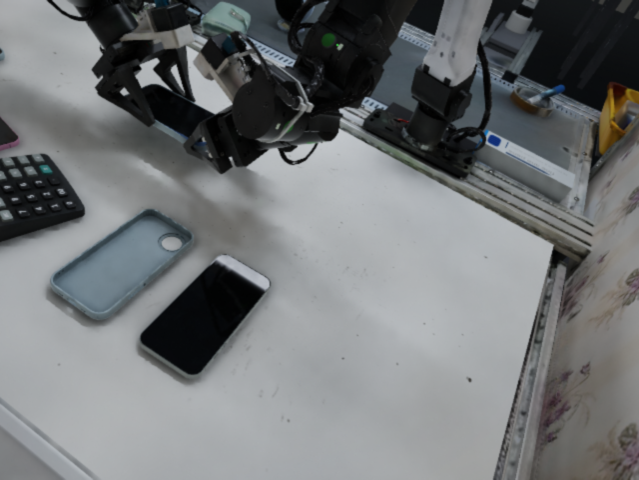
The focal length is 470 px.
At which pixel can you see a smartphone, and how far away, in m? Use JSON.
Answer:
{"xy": [204, 329], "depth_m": 0.465}

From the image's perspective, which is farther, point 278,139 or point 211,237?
point 211,237

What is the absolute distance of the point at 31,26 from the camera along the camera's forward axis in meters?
0.780

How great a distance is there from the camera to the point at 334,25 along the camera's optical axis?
1.587 ft

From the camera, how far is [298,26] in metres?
0.532

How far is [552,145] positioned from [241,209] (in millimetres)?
699

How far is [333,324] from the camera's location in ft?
1.716

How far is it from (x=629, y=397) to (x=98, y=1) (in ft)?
2.400

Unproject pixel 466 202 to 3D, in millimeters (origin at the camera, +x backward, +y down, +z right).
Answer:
(-755, -59, 233)

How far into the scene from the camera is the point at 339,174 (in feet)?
2.357

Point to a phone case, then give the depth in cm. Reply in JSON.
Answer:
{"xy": [83, 286], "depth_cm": 46.8}

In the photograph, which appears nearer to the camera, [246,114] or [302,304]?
[246,114]

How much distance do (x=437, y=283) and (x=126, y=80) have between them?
1.540 ft

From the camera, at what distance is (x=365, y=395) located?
47.4 centimetres

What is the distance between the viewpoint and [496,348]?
0.563 m

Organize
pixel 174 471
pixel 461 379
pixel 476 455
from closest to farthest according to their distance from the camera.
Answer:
1. pixel 174 471
2. pixel 476 455
3. pixel 461 379

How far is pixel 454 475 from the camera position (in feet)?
1.451

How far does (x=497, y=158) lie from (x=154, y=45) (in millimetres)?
589

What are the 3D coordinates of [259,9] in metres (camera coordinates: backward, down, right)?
(-1.078, -0.533, -0.140)
